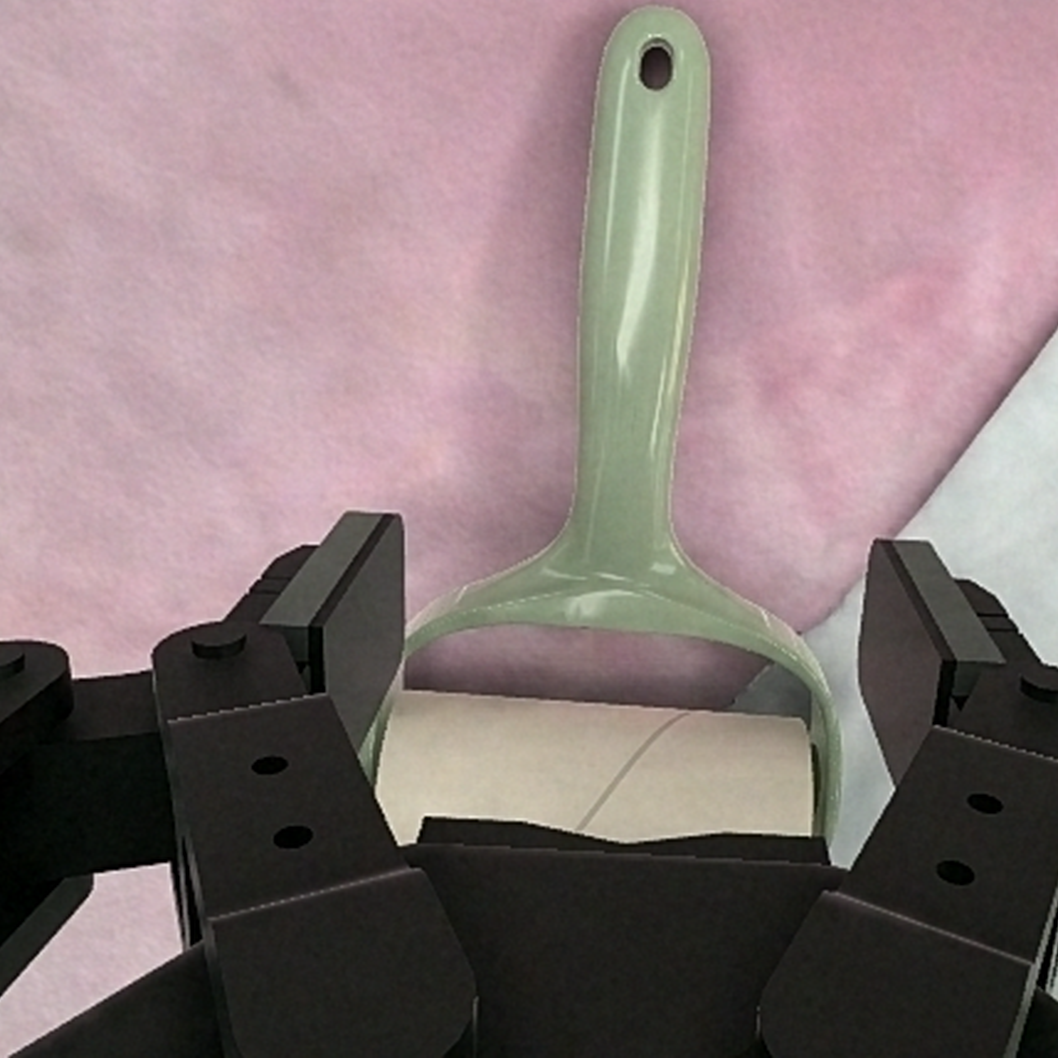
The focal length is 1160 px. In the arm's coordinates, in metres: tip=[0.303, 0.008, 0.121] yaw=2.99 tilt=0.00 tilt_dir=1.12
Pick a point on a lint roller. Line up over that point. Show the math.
Lint roller: at (635, 432)
Going straight down, the gripper lands at: (642, 421)
Offset right in the picture ~ -0.002 m
Offset up in the picture ~ -0.002 m
Picture right, in the arm's axes = (cos(yaw), sin(yaw)) = (cos(2.99), sin(2.99)) = (-0.989, 0.151)
Picture up, in the arm's axes = (-sin(yaw), cos(yaw)) = (-0.151, -0.989)
Move = offset right * picture right + offset up * picture up = -0.002 * (-0.989, 0.151) + (-0.002) * (-0.151, -0.989) = (0.002, 0.002) m
Target = tip + move = (0.303, 0.008) + (0.002, 0.002) = (0.305, 0.010) m
Length of the move = sqrt(0.002**2 + 0.002**2) = 0.003 m
Already lined up (within 0.02 m)? 0.003 < 0.02, so yes
